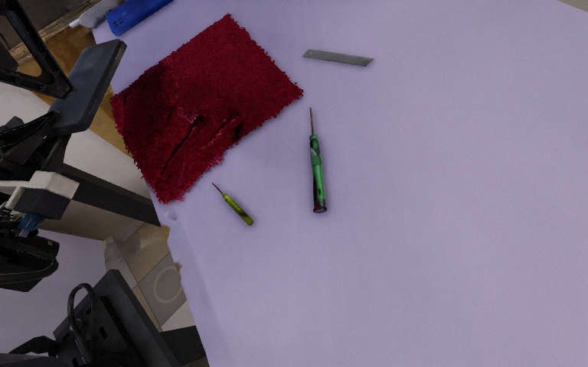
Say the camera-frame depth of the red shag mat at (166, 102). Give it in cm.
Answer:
42.4 cm
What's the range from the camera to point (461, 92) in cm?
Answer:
29.9 cm
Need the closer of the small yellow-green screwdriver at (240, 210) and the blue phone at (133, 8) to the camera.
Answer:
the small yellow-green screwdriver
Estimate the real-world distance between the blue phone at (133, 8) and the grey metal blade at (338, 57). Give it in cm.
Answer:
48.7 cm
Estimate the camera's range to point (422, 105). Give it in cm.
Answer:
30.6 cm
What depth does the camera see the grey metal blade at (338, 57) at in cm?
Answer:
36.5 cm
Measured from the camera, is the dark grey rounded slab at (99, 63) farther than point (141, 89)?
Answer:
nope
